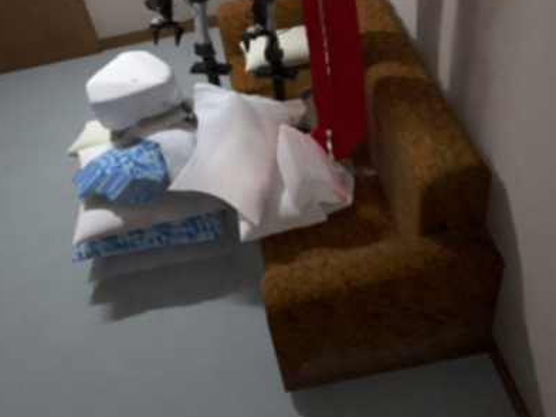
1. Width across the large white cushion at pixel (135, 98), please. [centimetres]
38
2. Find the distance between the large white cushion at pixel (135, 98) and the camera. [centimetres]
257
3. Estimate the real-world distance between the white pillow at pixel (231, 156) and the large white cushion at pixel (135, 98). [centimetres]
53
